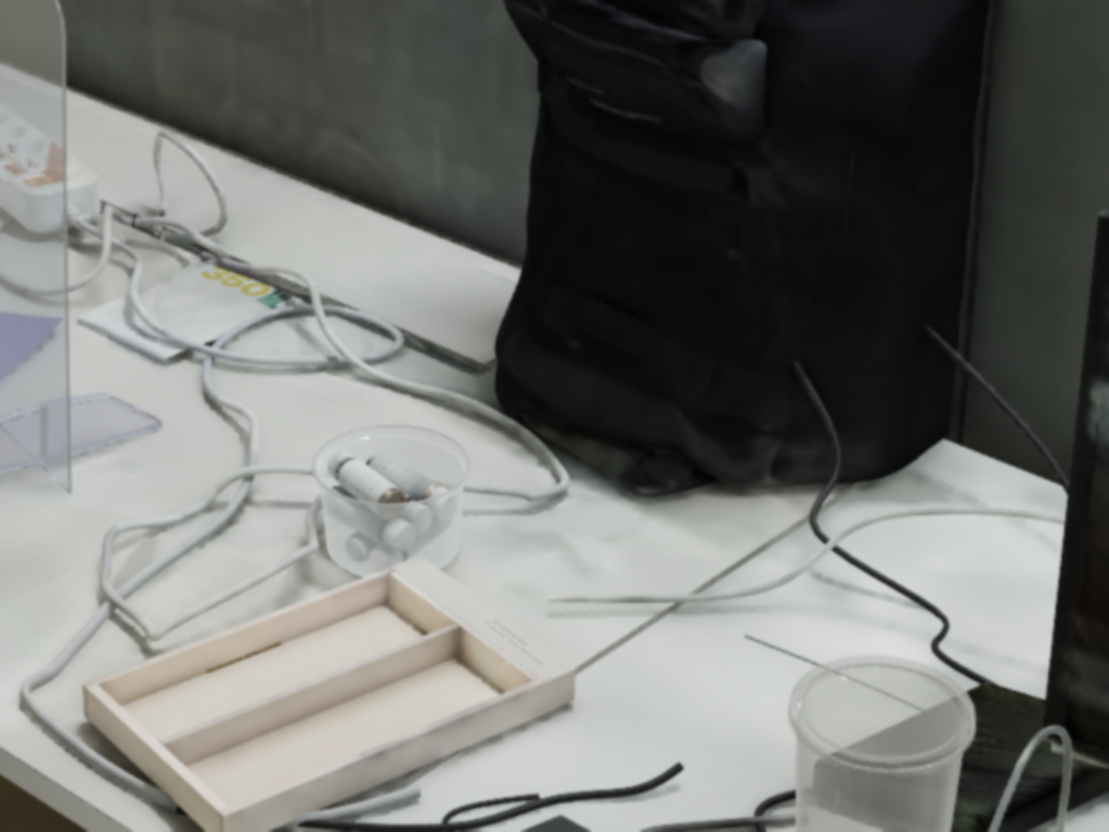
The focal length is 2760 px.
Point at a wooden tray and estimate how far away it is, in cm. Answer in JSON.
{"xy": [344, 721], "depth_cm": 185.9}
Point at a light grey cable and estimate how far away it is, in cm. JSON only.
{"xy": [270, 360], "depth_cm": 228.9}
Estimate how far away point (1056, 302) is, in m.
2.065
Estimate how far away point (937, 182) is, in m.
2.019
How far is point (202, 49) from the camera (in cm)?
267.4
